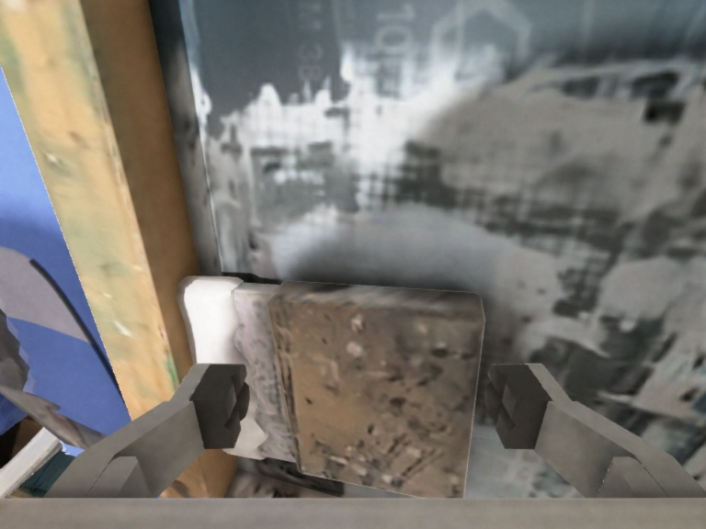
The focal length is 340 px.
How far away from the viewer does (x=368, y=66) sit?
10.3 cm

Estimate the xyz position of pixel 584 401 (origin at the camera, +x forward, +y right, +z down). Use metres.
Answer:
(0.131, 0.088, 0.052)

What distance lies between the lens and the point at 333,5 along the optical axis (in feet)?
0.323

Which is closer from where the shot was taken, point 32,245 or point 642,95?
point 642,95

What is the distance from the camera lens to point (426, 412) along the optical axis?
12.8 cm

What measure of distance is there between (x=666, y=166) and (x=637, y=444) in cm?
7.4

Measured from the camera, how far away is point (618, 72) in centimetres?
9.0

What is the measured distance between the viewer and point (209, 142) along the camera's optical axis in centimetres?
12.5

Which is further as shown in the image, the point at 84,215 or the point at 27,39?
the point at 84,215

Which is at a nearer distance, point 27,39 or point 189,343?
point 27,39

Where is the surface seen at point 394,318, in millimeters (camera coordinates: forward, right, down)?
(114, 14, 18)

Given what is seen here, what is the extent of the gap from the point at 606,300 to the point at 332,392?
10.2 centimetres

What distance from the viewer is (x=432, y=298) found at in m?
0.118

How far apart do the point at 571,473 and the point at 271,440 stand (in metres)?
0.127

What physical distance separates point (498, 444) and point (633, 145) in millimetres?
125

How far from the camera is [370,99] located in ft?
0.349

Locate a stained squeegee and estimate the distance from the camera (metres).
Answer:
[379,390], 0.129 metres

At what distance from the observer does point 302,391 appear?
5.46 inches
